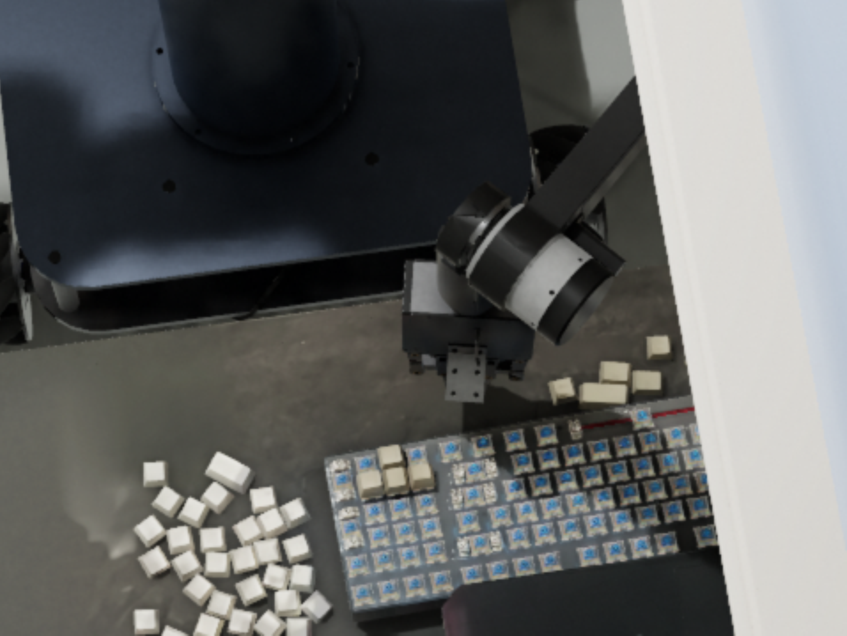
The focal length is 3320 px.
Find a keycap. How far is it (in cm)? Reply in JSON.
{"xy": [240, 473], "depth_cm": 248.9}
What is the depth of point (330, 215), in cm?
302.5
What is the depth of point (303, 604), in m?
2.462
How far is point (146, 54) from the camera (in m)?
3.085
